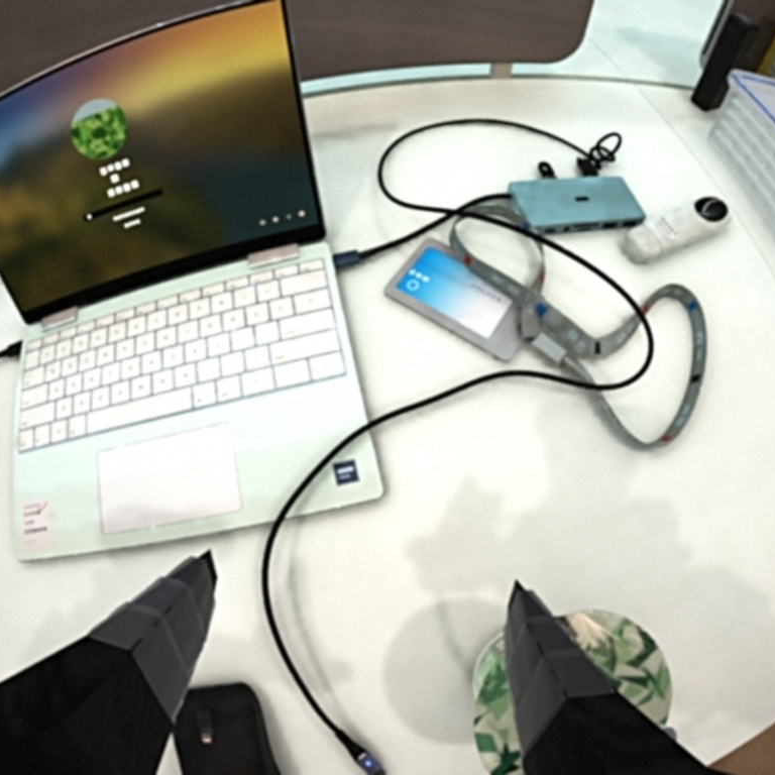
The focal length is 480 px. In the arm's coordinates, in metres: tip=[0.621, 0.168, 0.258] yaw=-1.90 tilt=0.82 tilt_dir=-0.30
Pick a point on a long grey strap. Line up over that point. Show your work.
Long grey strap: at (554, 319)
Where the gripper would land: (387, 583)
Error right in the image ≈ 0.107 m
Error up in the image ≈ 0.193 m
Image right, in the arm's axes = (cos(yaw), sin(yaw)) = (cos(-1.90), sin(-1.90)) = (-0.323, -0.946)
Image up, in the arm's axes = (-sin(yaw), cos(yaw)) = (0.946, -0.323)
Move = error right × image right + error up × image up = 0.107 × (-0.323, -0.946) + 0.193 × (0.946, -0.323) = (0.148, -0.164) m
Goal = tip + move = (0.621, 0.168) + (0.148, -0.164) = (0.769, 0.004) m
Distance to move = √(0.148² + (-0.164)²) = 0.221 m
Lined up to begin with (within 0.02 m)? 0.221 ≥ 0.02, so no
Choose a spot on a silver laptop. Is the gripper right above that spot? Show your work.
Silver laptop: at (96, 150)
Where the gripper would land: (387, 583)
Error right in the image ≈ -0.241 m
Error up in the image ≈ 0.253 m
Image right, in the arm's axes = (cos(yaw), sin(yaw)) = (cos(-1.90), sin(-1.90)) = (-0.323, -0.946)
Image up, in the arm's axes = (-sin(yaw), cos(yaw)) = (0.946, -0.323)
Move = error right × image right + error up × image up = -0.241 × (-0.323, -0.946) + 0.253 × (0.946, -0.323) = (0.317, 0.146) m
Goal = tip + move = (0.621, 0.168) + (0.317, 0.146) = (0.938, 0.314) m
Distance to move = √(0.317² + 0.146²) = 0.349 m
Lined up (within 0.02 m)? 0.349 ≥ 0.02, so no
